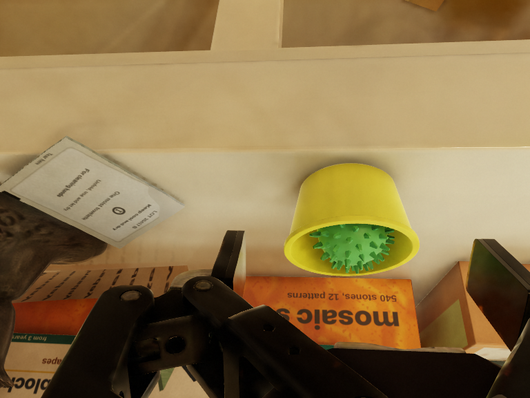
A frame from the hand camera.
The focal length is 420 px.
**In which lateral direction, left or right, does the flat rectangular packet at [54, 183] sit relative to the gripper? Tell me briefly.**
Looks like left.

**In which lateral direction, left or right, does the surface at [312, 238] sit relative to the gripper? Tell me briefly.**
Looks like left.

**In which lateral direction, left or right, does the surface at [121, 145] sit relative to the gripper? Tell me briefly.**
Looks like left.

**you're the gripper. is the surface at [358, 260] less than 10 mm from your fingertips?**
no

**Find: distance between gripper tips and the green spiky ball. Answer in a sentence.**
I estimate 17 mm.

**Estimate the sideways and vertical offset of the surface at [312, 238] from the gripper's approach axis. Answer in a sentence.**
It's 13 mm to the left and 17 mm down.

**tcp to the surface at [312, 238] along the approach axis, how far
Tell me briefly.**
Around 42 mm to go.

